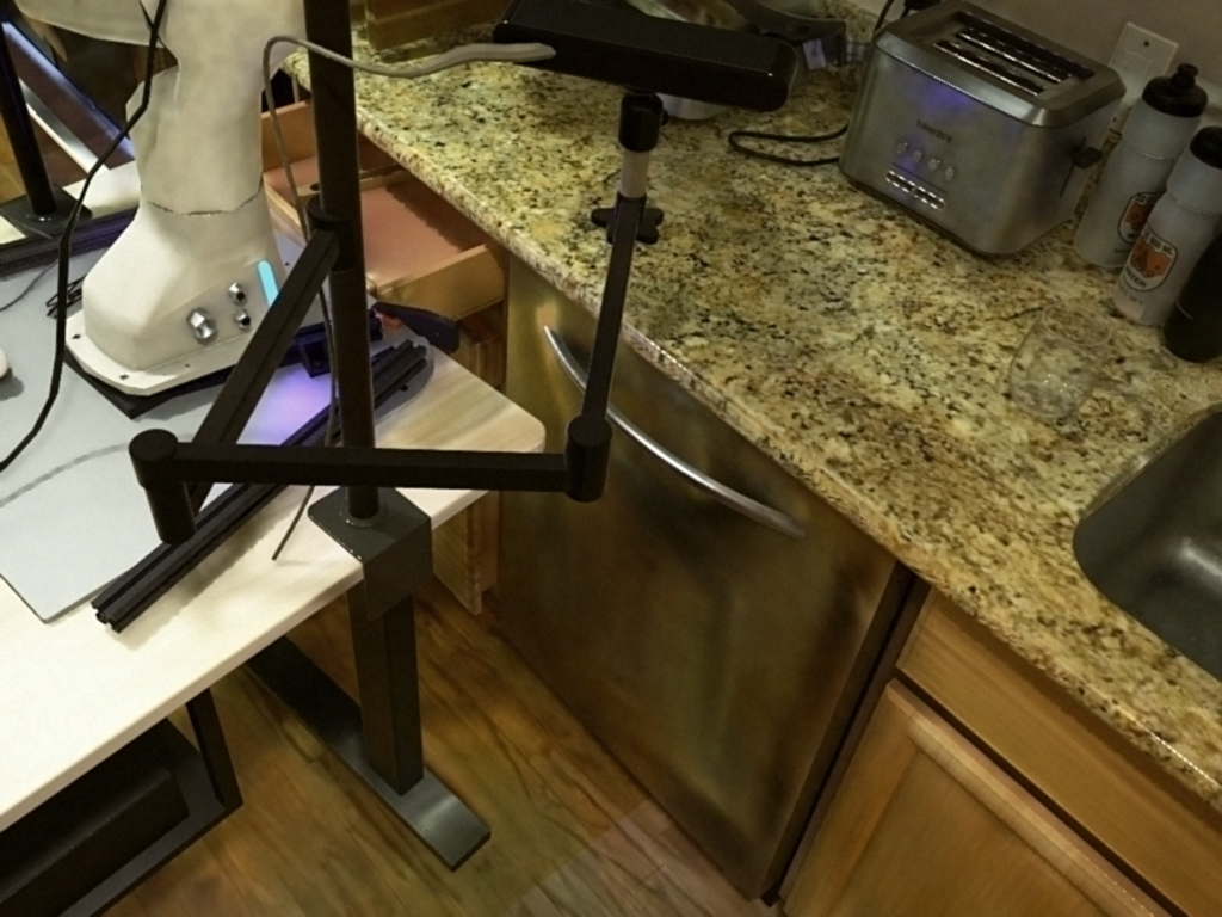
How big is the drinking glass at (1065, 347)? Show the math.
Real size: about 11.7 cm
Edges: (1032, 415), (1085, 308)
Size in the image = sqrt((1085 - 1032)^2 + (415 - 308)^2) = 119 px
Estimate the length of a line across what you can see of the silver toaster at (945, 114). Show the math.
Real size: about 29.4 cm
Edges: (861, 75), (1086, 180)
Size in the image = sqrt((1086 - 861)^2 + (180 - 75)^2) = 248 px
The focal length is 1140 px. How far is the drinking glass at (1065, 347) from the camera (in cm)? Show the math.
Depth = focal length * real size / size in the image = 1140 * 11.7 / 119 = 112.1 cm
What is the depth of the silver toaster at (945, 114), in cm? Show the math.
Depth = focal length * real size / size in the image = 1140 * 29.4 / 248 = 135.1 cm
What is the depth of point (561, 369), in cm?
138.4
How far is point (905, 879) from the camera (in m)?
1.340
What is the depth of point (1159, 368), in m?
1.247
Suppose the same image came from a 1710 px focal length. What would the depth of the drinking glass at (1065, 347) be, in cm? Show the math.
Depth = focal length * real size / size in the image = 1710 * 11.7 / 119 = 168.1 cm
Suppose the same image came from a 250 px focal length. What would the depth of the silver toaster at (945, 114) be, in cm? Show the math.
Depth = focal length * real size / size in the image = 250 * 29.4 / 248 = 29.6 cm
